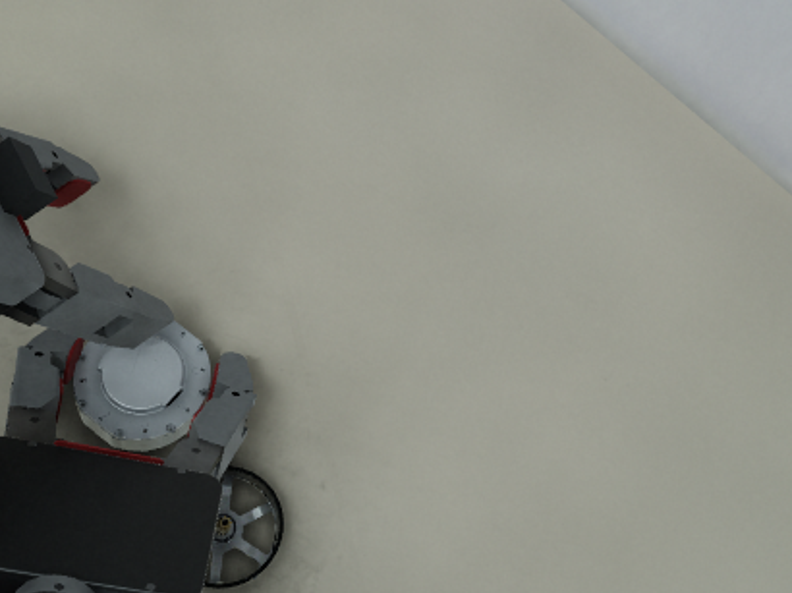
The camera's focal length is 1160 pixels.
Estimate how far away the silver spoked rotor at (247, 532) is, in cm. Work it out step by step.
Real span ≈ 7.8 cm
Opposite edges: (238, 586), (257, 475)
Apparent span = √((257 − 238)² + (586 − 475)²) = 113 px
Distance from the camera = focal length × real span ÷ apparent span = 1160 × 7.8 ÷ 113 = 80.1 cm
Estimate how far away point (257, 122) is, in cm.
100.7
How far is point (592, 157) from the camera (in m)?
1.10
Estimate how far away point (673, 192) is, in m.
1.12
